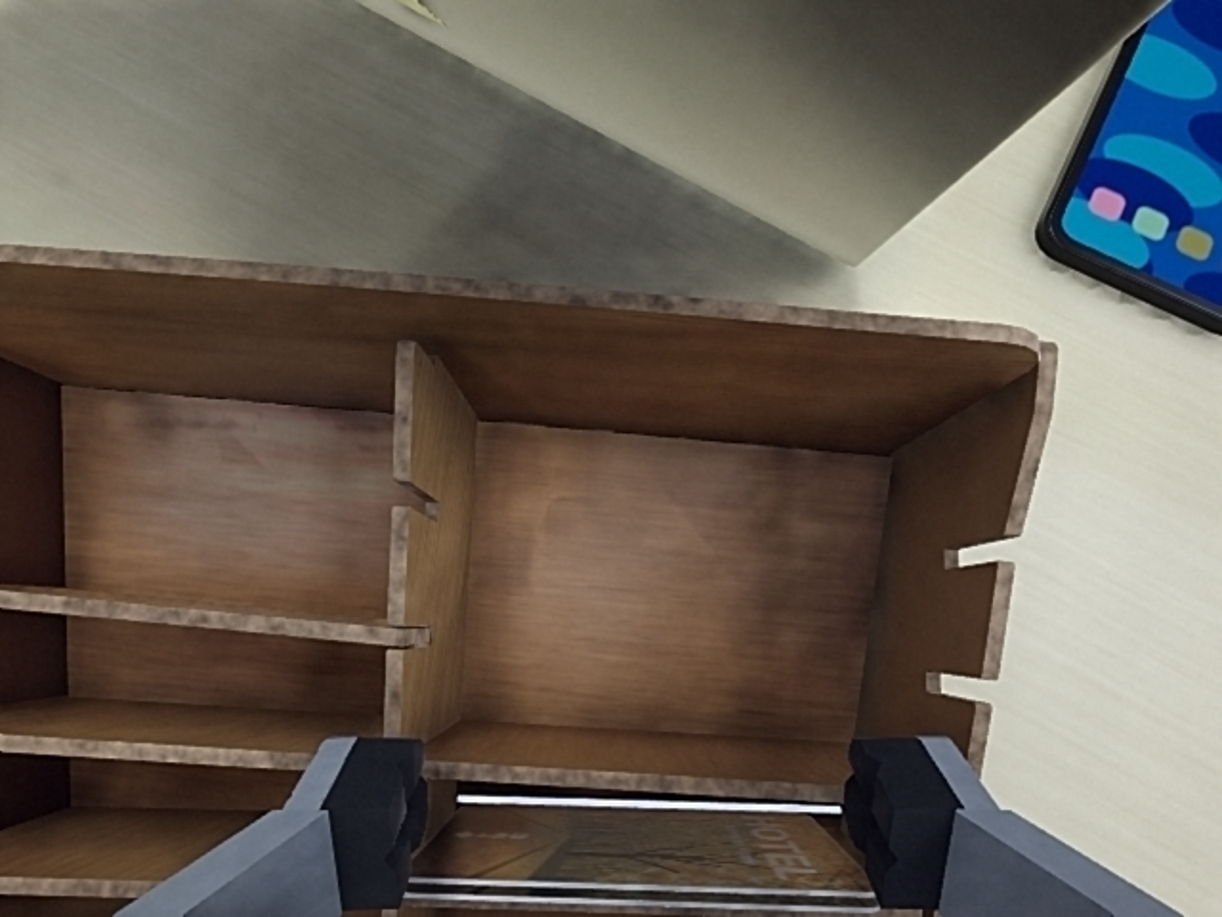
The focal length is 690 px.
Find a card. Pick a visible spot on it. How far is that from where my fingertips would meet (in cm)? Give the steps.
Where the fingertips would meet: at (636, 765), depth ≈ 11.5 cm
Card: at (579, 837), depth ≈ 14.7 cm
Ahead = object depth - fingertip depth = 14.7 - 11.5 = 3.2 cm
Right of the fingertips ≈ -1.1 cm
Down from the fingertips ≈ 2.9 cm
Distance = √(ahead² + right² + down²) = √(3.2² + (-1.1)² + 2.9²) = 4.5 cm
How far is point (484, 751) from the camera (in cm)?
13.3
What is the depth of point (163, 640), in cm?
17.1
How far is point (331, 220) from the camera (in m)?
0.256
